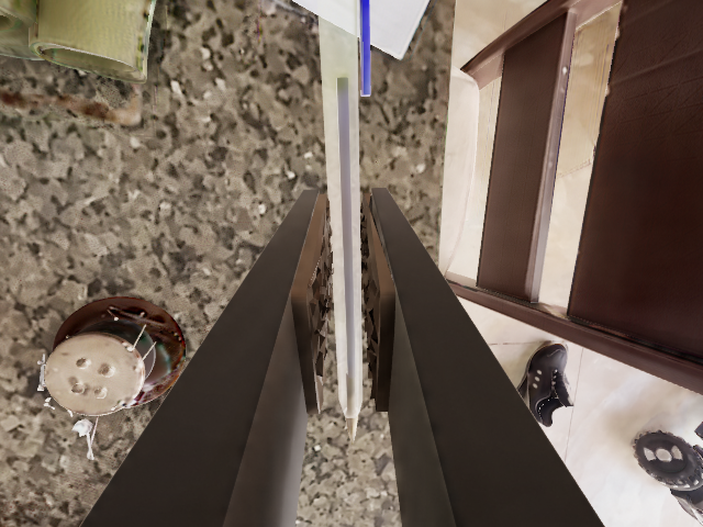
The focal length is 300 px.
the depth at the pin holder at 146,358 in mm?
178 mm

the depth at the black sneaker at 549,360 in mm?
1076 mm

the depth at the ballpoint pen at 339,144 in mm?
68 mm

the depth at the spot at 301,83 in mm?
187 mm

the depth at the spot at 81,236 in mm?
179 mm

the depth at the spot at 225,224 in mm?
191 mm

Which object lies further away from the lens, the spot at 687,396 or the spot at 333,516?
The spot at 687,396

